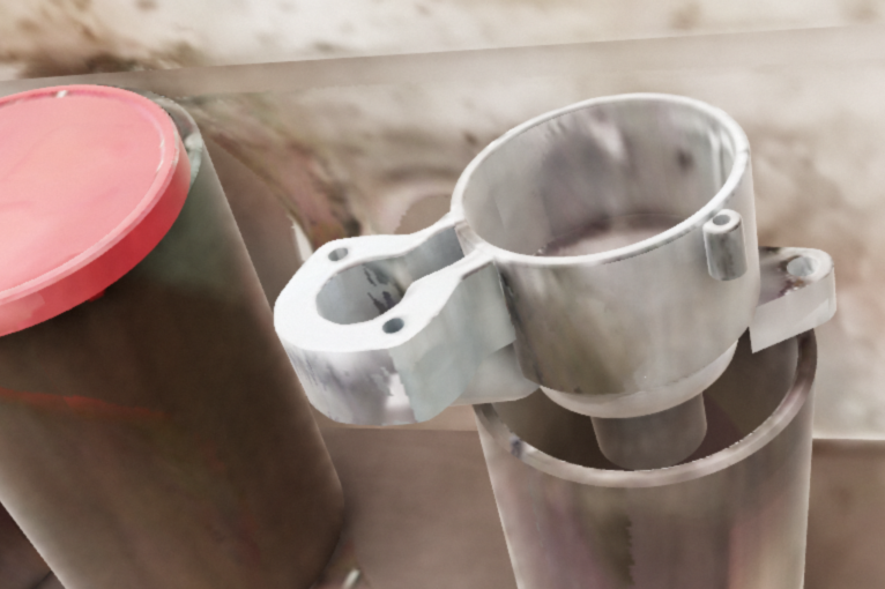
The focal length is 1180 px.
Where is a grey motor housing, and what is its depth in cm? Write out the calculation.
Pixel: (603, 281)
Opposite edges: (384, 426), (754, 198)
Size in the image = √((754 - 384)² + (426 - 198)²) = 435 px
Real size ≈ 10.4 cm
Distance from the camera = focal length · real size / size in the image = 1180 · 10.4 / 435 = 28.2 cm
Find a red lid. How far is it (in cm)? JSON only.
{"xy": [53, 203], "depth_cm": 32.2}
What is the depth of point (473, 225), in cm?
30.8
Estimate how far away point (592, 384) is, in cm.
29.7
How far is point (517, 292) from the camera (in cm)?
28.5
